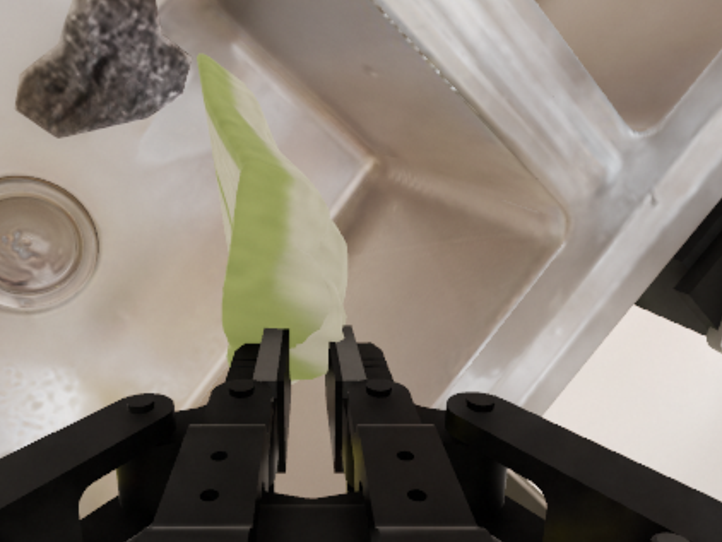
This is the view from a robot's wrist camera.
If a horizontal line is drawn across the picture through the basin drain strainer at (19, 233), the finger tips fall below it.
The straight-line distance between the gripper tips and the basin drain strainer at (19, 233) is 417mm.
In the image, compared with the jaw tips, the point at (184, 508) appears lower.
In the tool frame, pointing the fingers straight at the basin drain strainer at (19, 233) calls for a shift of 241mm to the left and 30mm down.
